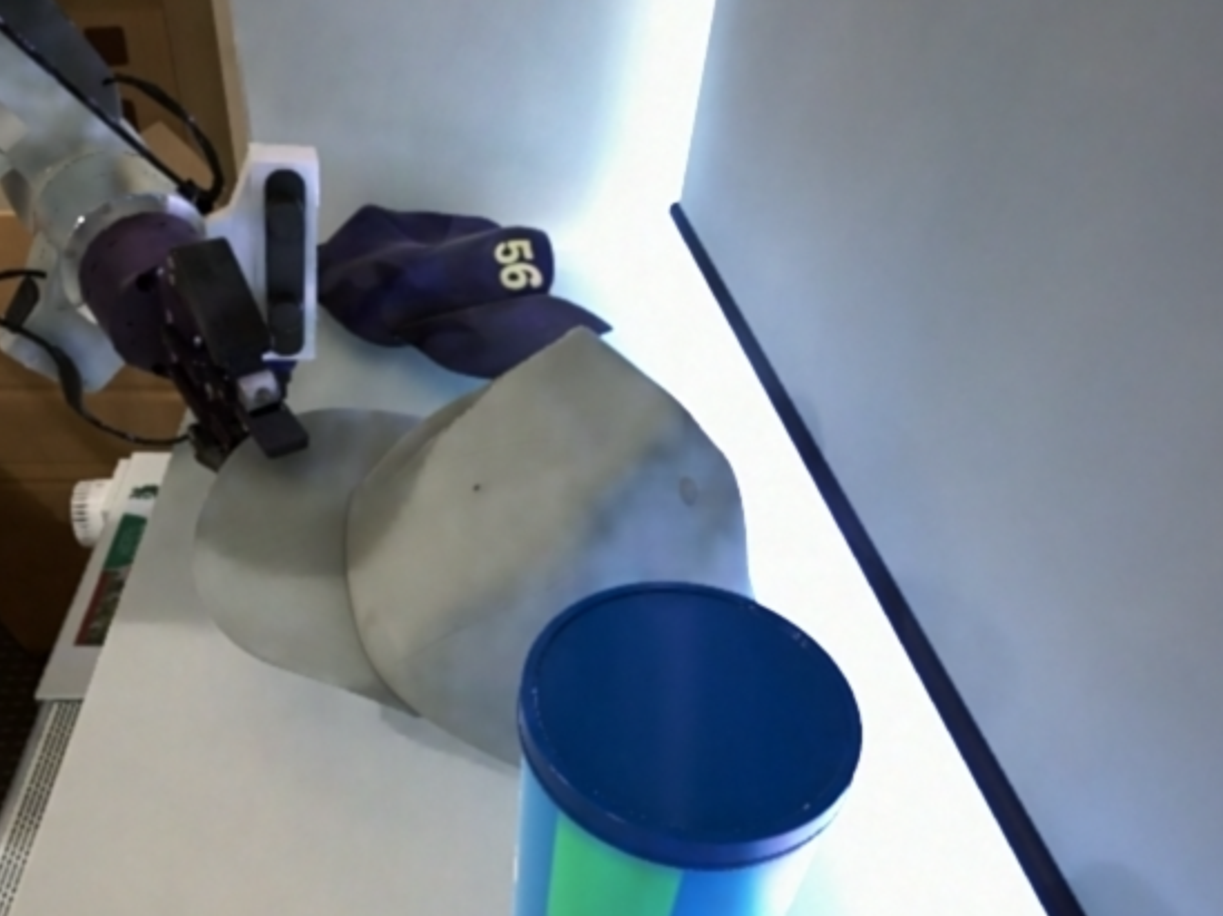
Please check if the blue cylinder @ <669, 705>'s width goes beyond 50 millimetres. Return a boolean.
true
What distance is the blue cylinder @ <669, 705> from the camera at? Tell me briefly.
About 226 millimetres from the camera.
